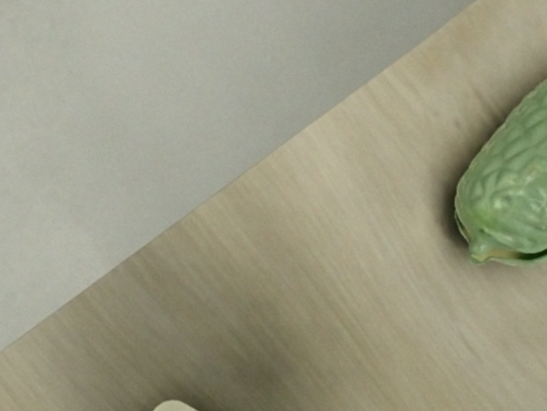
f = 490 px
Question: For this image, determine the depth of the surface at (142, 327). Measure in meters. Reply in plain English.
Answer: The camera is 0.169 meters from the surface at (142, 327).

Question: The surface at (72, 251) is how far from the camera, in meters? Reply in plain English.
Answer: It's roughly 0.870 meters from the lens.

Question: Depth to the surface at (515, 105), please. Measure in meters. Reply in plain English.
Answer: About 0.198 meters from the camera.

